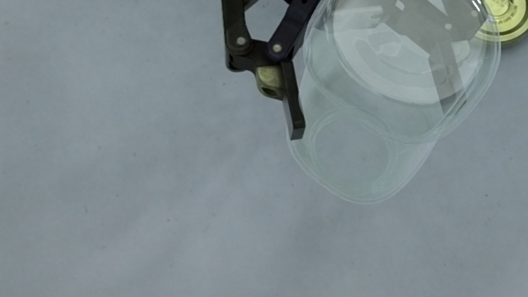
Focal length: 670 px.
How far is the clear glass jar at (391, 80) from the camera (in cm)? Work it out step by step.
Physical size ~ 7.8 cm
Edge pixels: (312, 14), (452, 131)
Size in the image = sqrt((452 - 312)**2 + (131 - 14)**2) = 182 px
Depth = focal length * physical size / size in the image = 670 * 7.8 / 182 = 28.7 cm
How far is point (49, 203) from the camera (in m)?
0.515
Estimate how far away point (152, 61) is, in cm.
54.2
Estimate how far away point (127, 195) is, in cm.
51.4
